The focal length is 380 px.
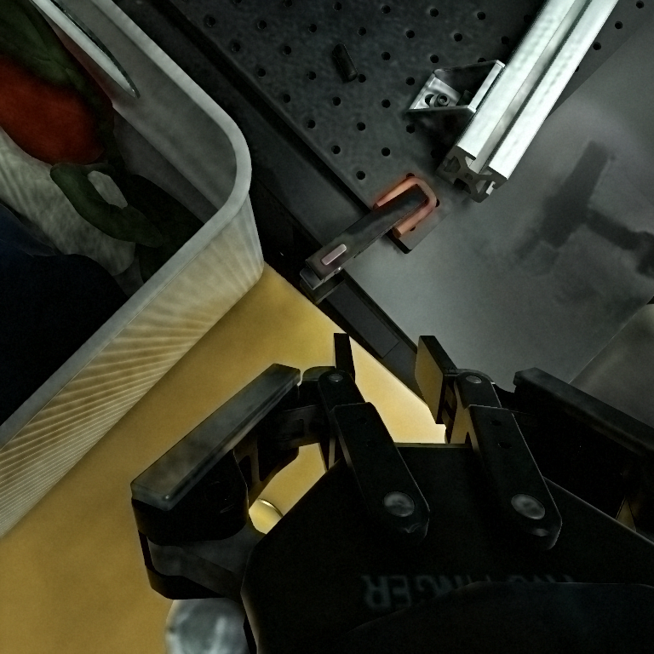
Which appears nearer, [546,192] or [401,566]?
[401,566]

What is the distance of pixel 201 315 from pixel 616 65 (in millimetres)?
373

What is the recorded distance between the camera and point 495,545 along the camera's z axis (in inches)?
2.86

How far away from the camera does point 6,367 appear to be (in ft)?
0.718

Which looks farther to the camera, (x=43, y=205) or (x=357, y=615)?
(x=43, y=205)

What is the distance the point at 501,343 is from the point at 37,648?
40.2 cm

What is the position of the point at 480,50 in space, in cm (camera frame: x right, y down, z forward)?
(11.4, -20.5, 28.0)

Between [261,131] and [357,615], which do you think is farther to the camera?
[261,131]

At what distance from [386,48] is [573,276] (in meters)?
0.219

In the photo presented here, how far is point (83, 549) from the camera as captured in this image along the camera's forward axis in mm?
275

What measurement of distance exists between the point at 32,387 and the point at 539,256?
0.361 meters

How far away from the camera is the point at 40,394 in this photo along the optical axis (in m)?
0.122

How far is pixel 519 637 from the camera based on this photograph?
36 mm

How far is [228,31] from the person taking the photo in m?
0.269

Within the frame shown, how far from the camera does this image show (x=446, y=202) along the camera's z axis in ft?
0.890

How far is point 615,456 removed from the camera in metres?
0.099

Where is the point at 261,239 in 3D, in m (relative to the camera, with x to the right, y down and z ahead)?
(-0.180, -0.241, 1.042)

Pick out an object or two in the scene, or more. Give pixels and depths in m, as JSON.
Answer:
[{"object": "small dark cylinder", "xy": [351, 67], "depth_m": 0.263}]
